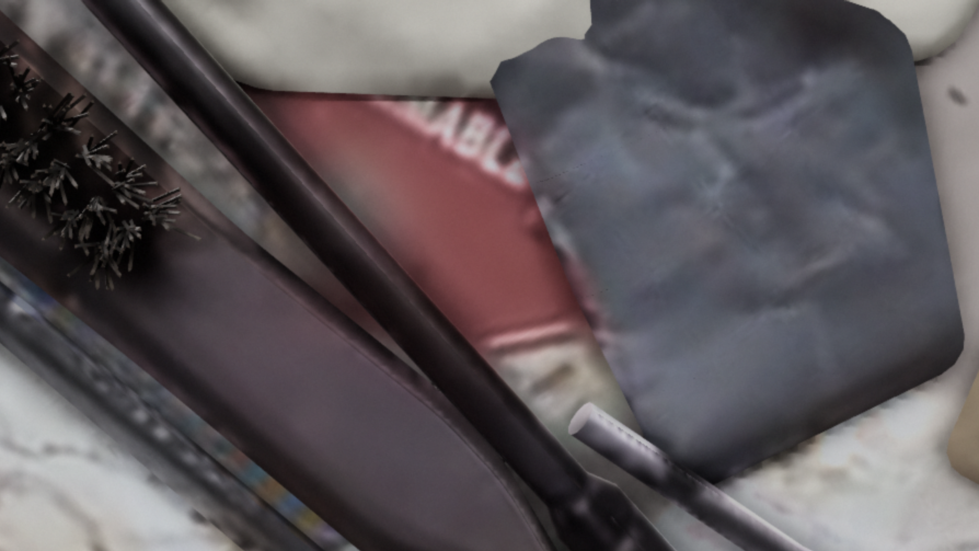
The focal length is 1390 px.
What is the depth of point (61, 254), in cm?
24.4
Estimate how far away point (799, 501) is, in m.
0.27
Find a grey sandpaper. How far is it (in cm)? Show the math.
Pixel: (676, 221)
Edges: (566, 276), (927, 135)
Span in pixels = sqrt((927 - 566)^2 + (276 - 135)^2) = 388 px
True span ≈ 6.3 cm
Depth = focal length * true span / span in pixels = 1390 * 6.3 / 388 = 22.6 cm
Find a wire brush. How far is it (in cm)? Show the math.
Pixel: (217, 347)
Edges: (107, 340), (219, 210)
Span in pixels = sqrt((219 - 107)^2 + (340 - 210)^2) = 172 px
True span ≈ 3.1 cm
Depth = focal length * true span / span in pixels = 1390 * 3.1 / 172 = 25.1 cm
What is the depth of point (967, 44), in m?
0.23
